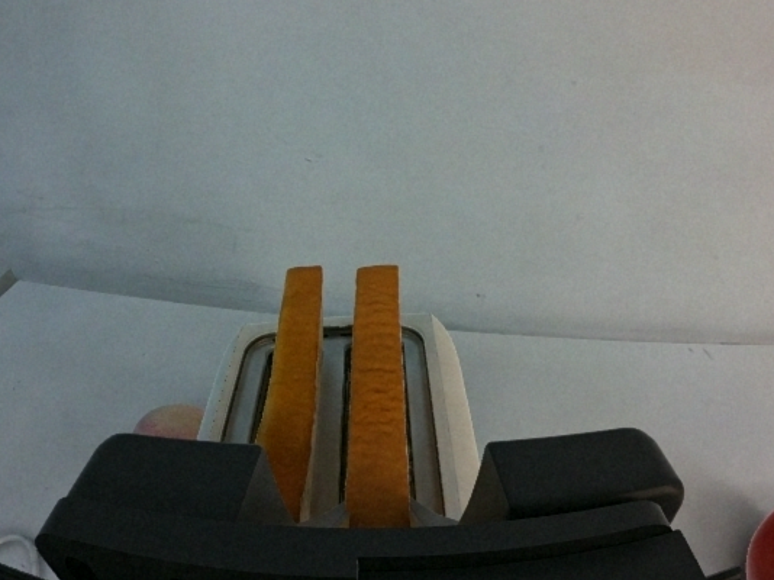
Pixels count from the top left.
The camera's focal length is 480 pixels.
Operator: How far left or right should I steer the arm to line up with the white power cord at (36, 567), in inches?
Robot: left: 10.6 inches
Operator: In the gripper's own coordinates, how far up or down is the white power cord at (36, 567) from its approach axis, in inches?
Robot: down: 7.6 inches
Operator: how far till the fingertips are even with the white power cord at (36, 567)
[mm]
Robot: 47 millimeters
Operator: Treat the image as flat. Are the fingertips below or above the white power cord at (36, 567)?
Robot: above
